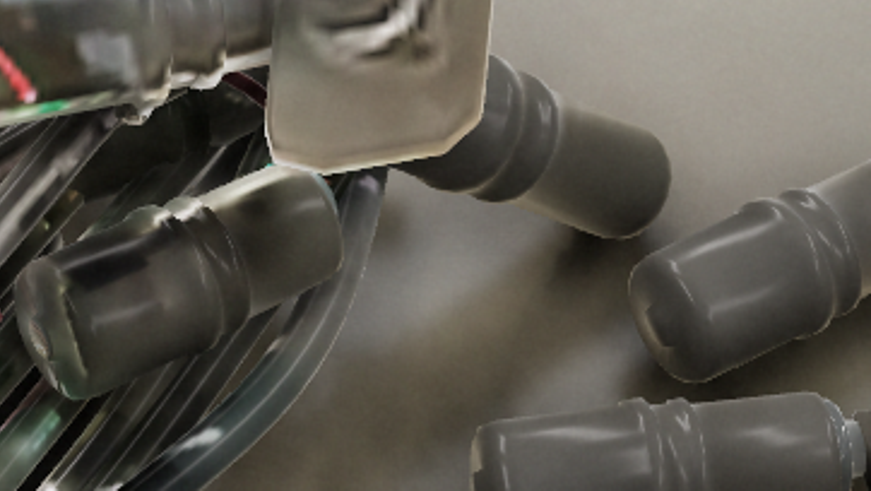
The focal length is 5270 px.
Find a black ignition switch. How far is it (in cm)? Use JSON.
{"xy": [318, 3], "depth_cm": 77.5}
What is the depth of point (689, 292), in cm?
82.8
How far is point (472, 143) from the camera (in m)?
0.831
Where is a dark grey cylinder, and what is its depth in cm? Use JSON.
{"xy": [210, 239], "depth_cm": 79.8}
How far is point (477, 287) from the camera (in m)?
0.859
